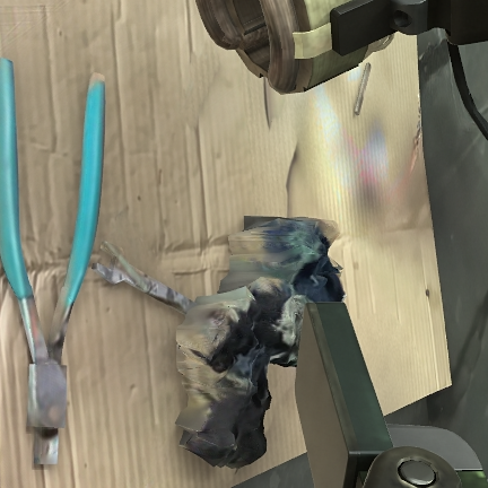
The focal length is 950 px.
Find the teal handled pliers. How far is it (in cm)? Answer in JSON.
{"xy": [44, 388], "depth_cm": 56.1}
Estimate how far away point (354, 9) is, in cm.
41.8
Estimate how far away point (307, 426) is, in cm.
16.1
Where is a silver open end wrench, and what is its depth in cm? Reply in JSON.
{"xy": [176, 301], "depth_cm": 67.6}
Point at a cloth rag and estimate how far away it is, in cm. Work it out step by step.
Location: (233, 319)
Edges: (189, 450), (309, 218)
Span in the image = sqrt((309 - 189)^2 + (450 - 218)^2) = 261 px
True span: about 19.5 cm
Distance = focal length * true span / span in the image = 950 * 19.5 / 261 = 71.0 cm
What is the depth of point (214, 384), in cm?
66.5
